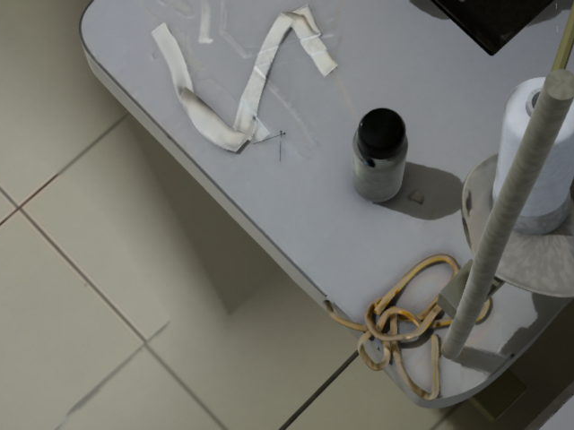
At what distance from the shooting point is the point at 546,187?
44.55 inches

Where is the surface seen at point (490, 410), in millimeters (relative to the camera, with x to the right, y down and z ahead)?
(259, 249, 1975)

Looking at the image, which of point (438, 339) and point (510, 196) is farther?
point (438, 339)

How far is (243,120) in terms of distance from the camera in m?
1.371

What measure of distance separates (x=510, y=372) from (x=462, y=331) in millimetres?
805

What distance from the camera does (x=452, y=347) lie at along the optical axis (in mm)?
1262

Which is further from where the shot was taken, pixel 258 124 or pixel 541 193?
pixel 258 124

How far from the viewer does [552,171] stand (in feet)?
3.634

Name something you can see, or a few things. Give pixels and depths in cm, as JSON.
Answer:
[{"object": "small bottle", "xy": [378, 189], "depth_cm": 131.0}, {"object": "stand", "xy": [568, 256], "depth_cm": 119.1}, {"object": "narrow white strip", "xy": [240, 132], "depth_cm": 136.7}, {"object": "tan cord", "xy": [380, 303], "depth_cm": 130.7}]

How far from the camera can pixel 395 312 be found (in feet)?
4.278

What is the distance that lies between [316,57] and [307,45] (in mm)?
15

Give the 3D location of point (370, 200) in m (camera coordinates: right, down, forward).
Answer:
(0.073, -0.013, 1.341)

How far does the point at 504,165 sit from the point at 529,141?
0.298m

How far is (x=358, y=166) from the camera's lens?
1278mm

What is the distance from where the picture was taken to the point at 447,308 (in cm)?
119.8

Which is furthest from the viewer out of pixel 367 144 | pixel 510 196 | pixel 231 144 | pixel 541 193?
pixel 231 144

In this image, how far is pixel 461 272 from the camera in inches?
46.84
